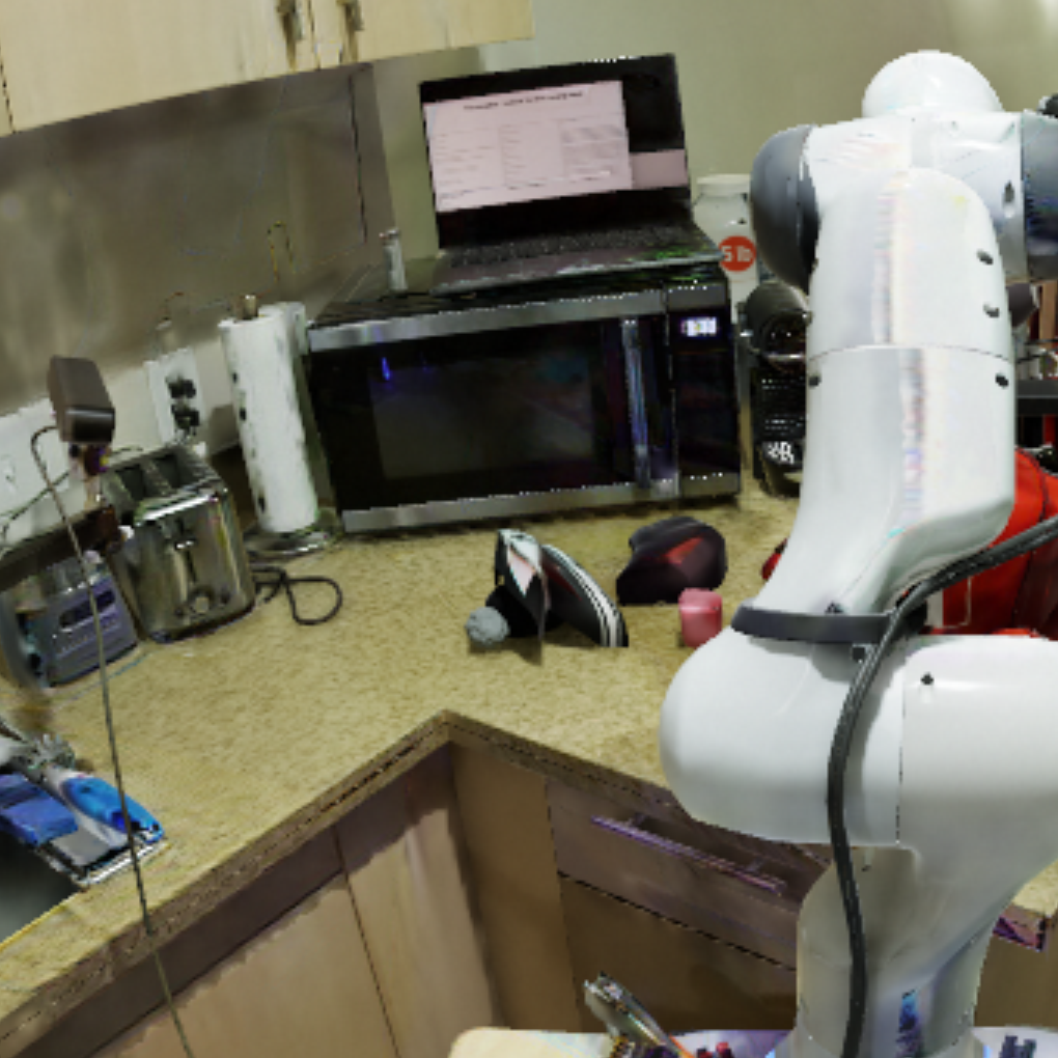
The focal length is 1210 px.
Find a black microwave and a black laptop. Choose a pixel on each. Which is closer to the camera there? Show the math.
Black microwave: at (546, 371), depth ≈ 143.4 cm
Black laptop: at (583, 163), depth ≈ 160.6 cm
Comparison: 143.4 < 160.6
Closer: black microwave
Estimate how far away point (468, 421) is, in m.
1.462
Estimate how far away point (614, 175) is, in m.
1.612
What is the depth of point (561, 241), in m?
1.577
